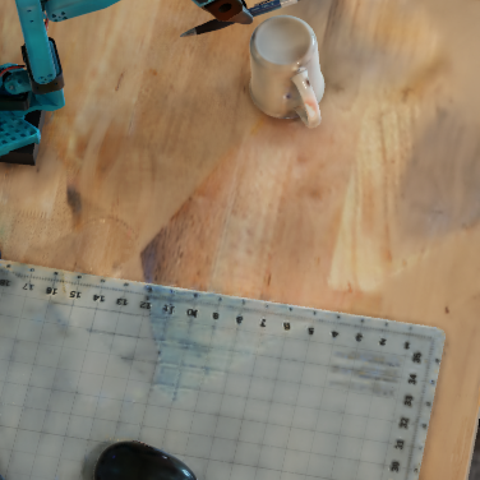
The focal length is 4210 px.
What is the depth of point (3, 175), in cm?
455.6
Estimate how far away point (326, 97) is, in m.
4.55
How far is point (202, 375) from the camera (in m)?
4.39
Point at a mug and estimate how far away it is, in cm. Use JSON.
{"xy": [289, 73], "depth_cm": 447.0}
